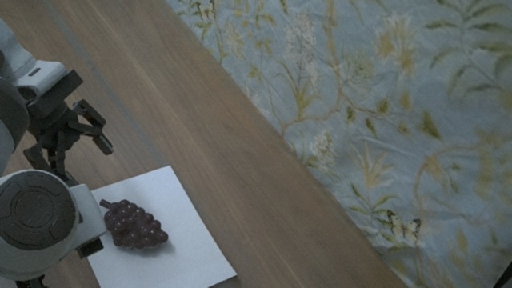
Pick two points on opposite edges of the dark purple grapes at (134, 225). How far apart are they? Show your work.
Real size ~ 7.7 cm
Opposite edges: (134, 203), (134, 247)
Apparent size = 247 - 203 = 44 px
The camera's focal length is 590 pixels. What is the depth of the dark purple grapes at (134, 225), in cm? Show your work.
Depth = focal length * real size / apparent size = 590 * 7.7 / 44 = 103.2 cm
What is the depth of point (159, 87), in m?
1.339
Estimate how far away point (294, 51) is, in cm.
116.4
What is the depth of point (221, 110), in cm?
132.6
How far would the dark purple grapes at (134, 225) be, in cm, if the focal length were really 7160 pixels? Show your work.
Depth = focal length * real size / apparent size = 7160 * 7.7 / 44 = 1253.0 cm
